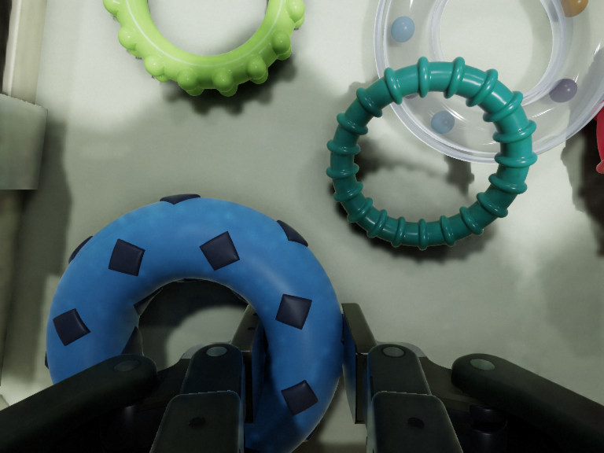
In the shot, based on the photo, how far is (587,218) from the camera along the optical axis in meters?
0.135

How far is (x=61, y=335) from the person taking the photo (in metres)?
0.102

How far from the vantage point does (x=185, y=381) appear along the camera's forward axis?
2.78 inches

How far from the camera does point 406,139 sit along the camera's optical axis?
13.1 cm

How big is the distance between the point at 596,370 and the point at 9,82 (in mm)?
242

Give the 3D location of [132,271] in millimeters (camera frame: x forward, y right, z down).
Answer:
(100, -48, 13)

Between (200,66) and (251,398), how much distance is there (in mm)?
103

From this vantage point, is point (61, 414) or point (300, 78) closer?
point (61, 414)

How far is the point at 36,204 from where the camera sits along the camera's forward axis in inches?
5.14

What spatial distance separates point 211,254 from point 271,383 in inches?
1.76

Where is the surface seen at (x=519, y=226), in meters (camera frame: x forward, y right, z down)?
(0.135, 0.084, 0.000)

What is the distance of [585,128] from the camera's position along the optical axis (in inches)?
5.18

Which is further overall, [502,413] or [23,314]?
[23,314]

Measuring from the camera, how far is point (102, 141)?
0.422 feet

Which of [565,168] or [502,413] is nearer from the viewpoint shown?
[502,413]

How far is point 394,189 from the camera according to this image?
133mm

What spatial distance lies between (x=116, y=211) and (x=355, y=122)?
9.3cm
